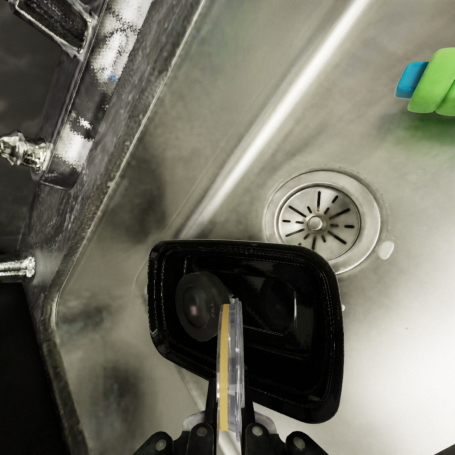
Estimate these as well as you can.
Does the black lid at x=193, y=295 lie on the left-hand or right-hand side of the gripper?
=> left
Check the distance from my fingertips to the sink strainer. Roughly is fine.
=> 19 cm
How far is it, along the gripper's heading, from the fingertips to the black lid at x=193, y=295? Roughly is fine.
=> 10 cm
